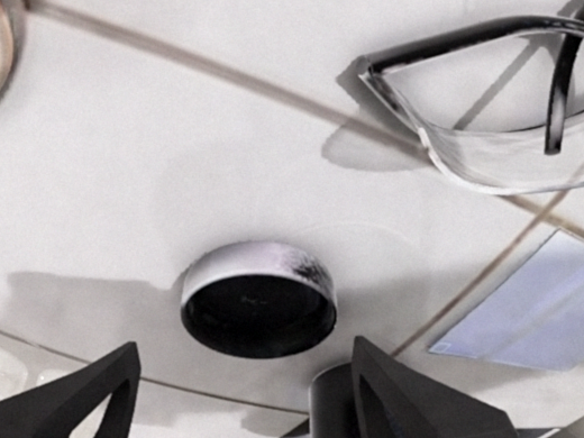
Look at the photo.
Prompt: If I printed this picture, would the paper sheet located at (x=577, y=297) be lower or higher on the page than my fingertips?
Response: higher

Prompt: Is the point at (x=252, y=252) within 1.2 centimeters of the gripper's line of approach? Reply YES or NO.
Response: NO

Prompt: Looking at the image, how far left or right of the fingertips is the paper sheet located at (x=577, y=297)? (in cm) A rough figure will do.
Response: right 18 centimeters

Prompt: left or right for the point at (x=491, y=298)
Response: right

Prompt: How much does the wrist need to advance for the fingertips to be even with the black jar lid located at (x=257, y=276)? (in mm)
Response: 34 millimeters

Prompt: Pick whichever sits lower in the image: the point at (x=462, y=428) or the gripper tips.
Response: the point at (x=462, y=428)

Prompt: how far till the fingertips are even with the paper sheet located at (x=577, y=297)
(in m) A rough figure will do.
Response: 0.04 meters

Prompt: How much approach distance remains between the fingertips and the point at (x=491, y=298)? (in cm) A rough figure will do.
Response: 4 centimeters

